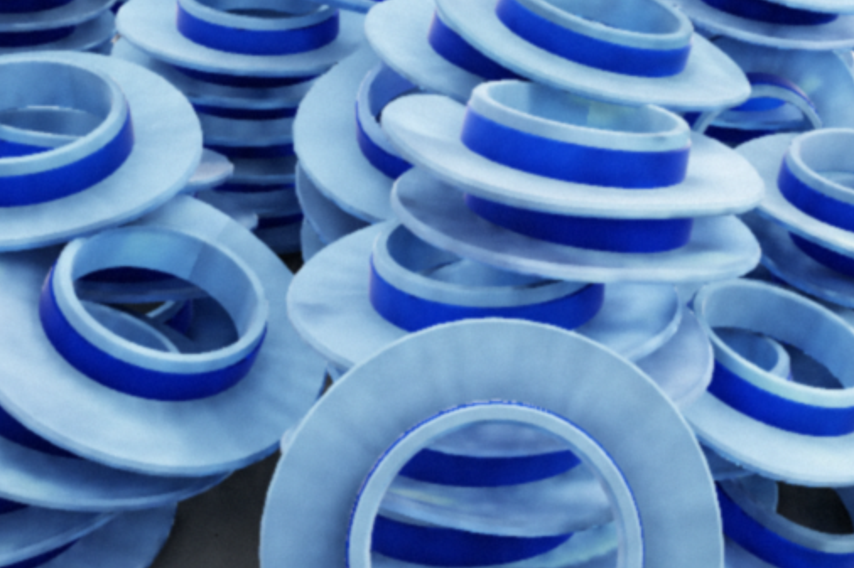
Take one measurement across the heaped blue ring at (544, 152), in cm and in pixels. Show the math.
Physical span ≈ 13.5 cm
Opposite edges: (381, 115), (764, 192)
Span in pixels = √((764 - 381)² + (192 - 115)²) = 391 px
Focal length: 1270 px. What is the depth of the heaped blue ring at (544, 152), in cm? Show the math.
Distance = focal length × physical span / span in pixels = 1270 × 13.5 / 391 = 43.8 cm
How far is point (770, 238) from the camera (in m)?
0.580
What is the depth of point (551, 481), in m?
0.408
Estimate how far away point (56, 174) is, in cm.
47.0
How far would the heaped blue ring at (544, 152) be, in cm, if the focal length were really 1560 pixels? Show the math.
Distance = focal length × physical span / span in pixels = 1560 × 13.5 / 391 = 53.9 cm
